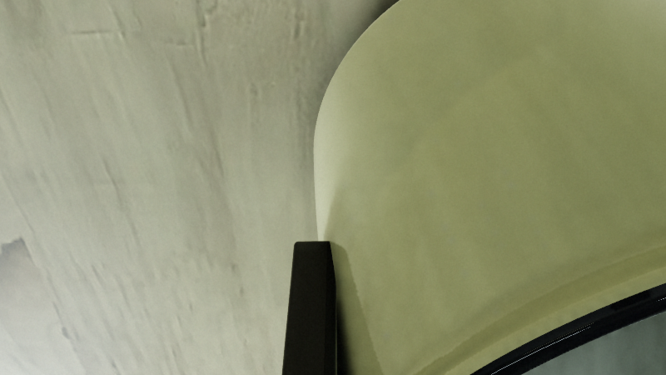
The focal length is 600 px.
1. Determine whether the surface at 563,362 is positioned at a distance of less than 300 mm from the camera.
yes
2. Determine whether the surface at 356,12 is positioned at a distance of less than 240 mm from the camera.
yes
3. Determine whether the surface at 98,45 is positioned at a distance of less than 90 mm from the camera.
no
